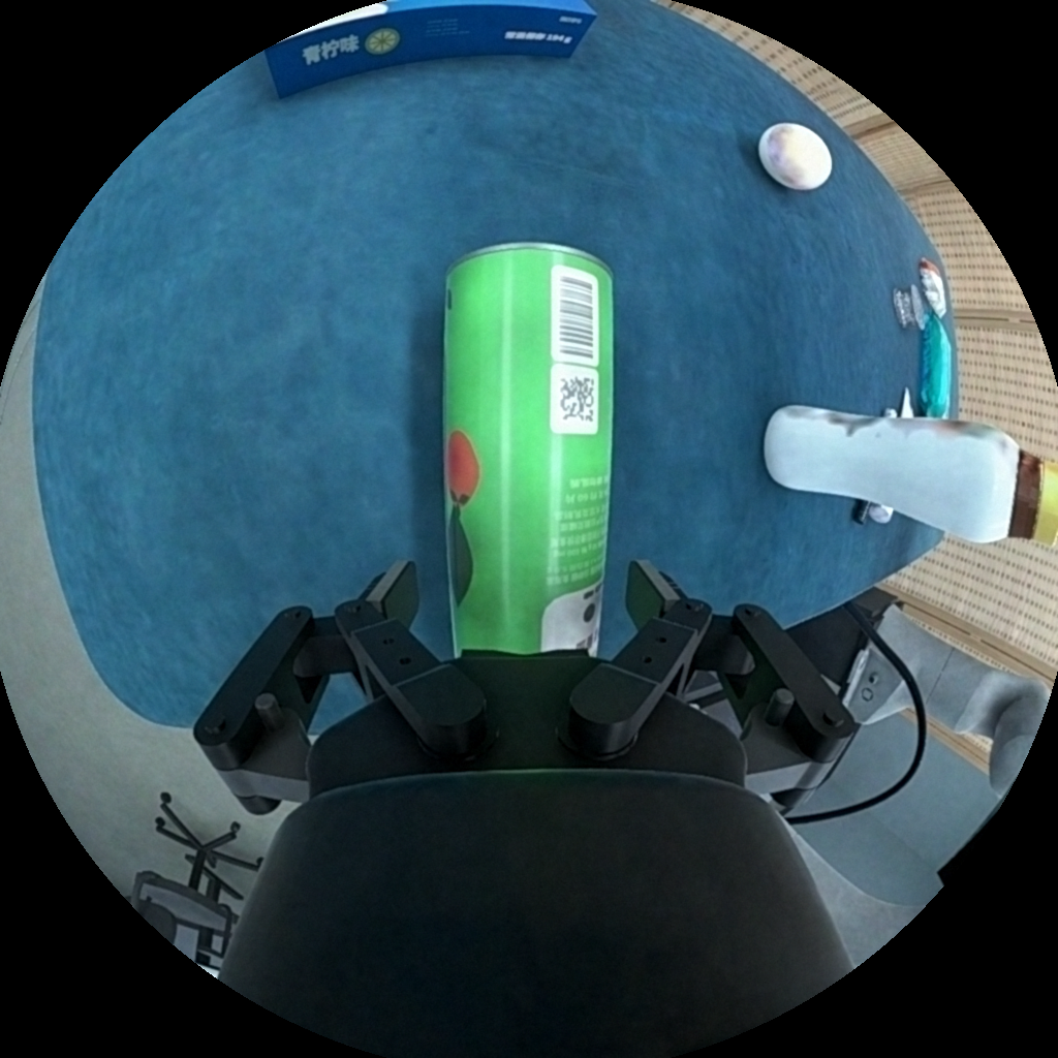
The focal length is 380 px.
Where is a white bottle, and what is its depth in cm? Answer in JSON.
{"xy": [939, 476], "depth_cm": 10.6}
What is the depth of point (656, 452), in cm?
20.3
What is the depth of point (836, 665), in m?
0.443
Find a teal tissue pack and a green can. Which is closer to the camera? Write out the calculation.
Teal tissue pack: at (929, 393), depth: about 29.0 cm
Green can: at (505, 587), depth: about 12.7 cm
Comparison: 12.7 < 29.0
Closer to the camera: green can
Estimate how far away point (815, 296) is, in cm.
21.3
